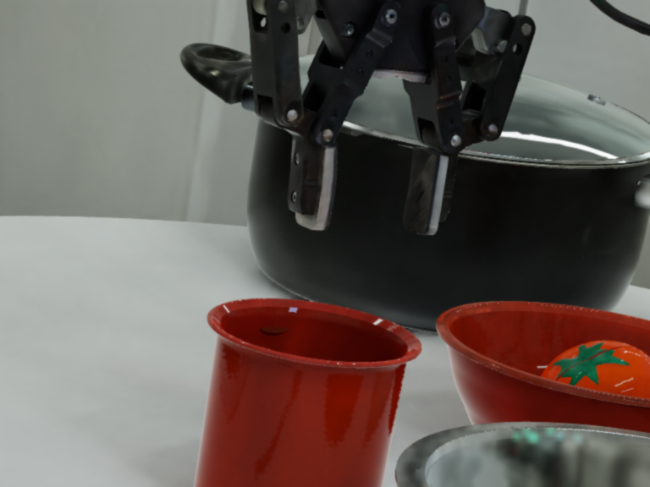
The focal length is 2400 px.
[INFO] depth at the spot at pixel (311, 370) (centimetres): 97
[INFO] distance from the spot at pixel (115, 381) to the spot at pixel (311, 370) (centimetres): 22
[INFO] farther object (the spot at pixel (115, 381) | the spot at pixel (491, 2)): spot at pixel (491, 2)
